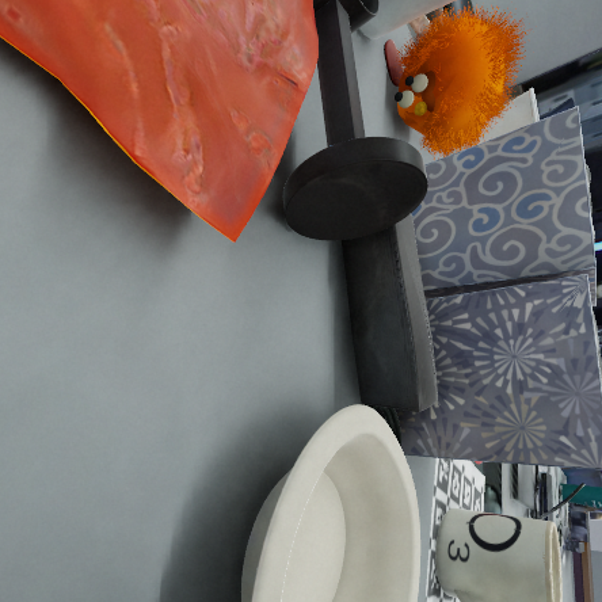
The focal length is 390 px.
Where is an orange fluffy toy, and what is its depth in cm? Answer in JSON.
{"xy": [446, 105], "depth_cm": 31.6}
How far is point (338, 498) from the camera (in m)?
0.235
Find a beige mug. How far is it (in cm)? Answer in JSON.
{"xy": [492, 575], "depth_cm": 34.4}
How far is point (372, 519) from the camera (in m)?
0.239
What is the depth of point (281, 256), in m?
0.210
